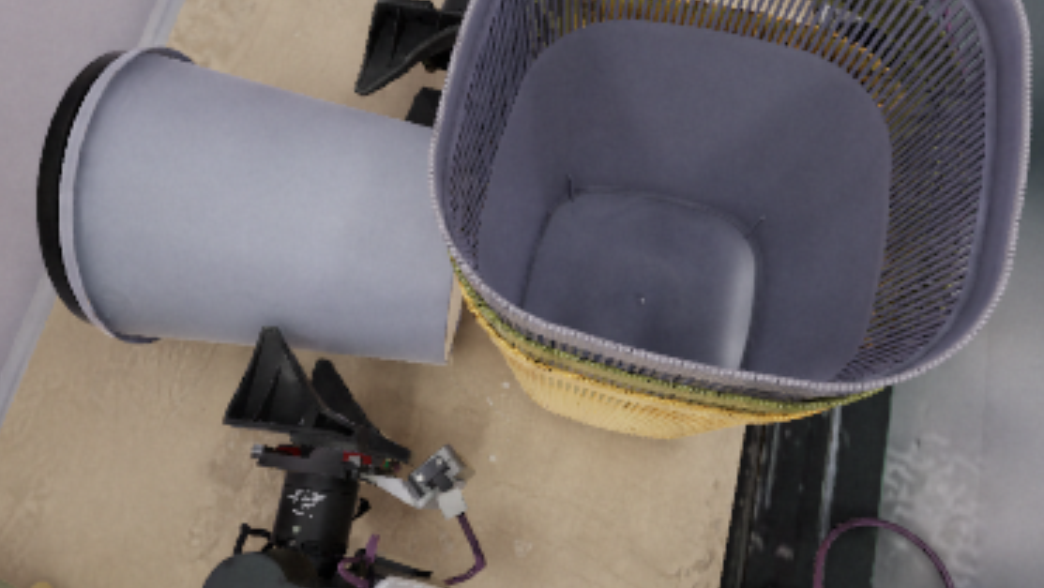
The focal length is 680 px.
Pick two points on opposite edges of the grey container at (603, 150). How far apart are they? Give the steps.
Actual size ≈ 25.8 cm
Edge pixels: (447, 68), (1023, 184)
Size in the image = √((1023 - 447)² + (184 - 68)²) = 588 px
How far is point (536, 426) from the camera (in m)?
0.652
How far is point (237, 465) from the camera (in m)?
0.651
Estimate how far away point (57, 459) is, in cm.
65.7
